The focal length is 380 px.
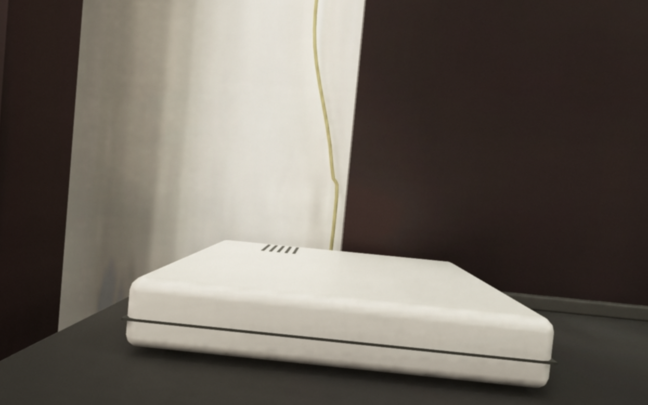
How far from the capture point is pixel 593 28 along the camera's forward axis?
0.274 meters

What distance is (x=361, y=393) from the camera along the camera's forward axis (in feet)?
0.449

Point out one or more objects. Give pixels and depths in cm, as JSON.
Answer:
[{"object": "white box", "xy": [390, 292], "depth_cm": 16.2}]

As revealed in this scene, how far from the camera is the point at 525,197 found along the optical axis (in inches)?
10.93

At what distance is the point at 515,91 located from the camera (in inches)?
10.87

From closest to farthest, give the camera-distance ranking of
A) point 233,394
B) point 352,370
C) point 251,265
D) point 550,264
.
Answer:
point 233,394
point 352,370
point 251,265
point 550,264

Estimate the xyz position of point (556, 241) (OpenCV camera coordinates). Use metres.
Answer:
(0.173, 0.029, 0.278)

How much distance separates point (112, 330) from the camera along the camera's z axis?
17.1cm

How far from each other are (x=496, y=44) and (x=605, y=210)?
0.147 metres

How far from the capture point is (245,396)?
127 mm

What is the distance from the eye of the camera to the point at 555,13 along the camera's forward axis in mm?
274

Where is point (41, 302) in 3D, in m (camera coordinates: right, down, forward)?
(-0.171, 0.061, 0.228)

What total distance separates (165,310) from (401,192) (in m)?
0.186

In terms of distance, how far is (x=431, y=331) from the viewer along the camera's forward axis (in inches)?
5.65

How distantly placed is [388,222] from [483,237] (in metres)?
0.071

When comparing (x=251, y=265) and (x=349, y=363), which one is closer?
(x=349, y=363)

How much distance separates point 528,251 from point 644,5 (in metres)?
0.197

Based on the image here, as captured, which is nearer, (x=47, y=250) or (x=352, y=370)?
(x=352, y=370)
